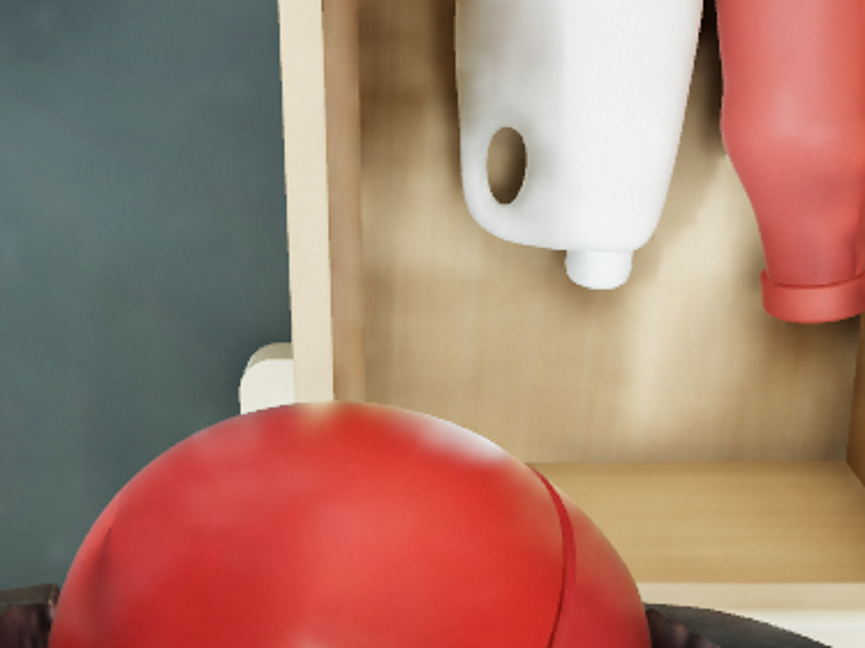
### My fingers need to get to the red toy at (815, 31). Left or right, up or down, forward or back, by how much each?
0.073 m right / 0.057 m up / 0.096 m forward

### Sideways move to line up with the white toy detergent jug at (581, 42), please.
0.035 m right

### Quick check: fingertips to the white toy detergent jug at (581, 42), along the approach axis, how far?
~0.098 m

